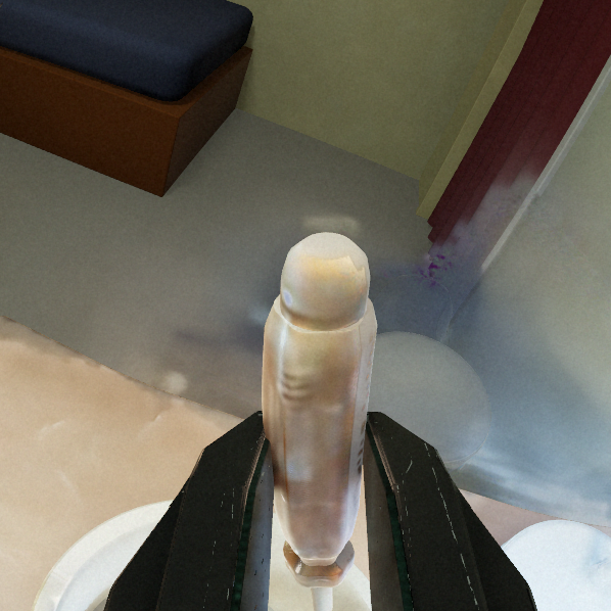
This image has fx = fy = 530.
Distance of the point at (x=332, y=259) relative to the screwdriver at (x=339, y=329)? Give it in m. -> 0.009
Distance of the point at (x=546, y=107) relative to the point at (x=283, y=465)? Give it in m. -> 1.333
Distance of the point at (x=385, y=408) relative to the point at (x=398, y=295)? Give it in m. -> 0.459
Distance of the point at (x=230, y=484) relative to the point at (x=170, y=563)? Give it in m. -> 0.013
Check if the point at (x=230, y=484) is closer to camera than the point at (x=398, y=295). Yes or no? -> yes
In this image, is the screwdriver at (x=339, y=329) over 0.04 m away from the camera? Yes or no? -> yes
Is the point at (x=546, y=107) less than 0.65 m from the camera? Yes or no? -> no
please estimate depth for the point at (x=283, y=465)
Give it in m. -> 0.077
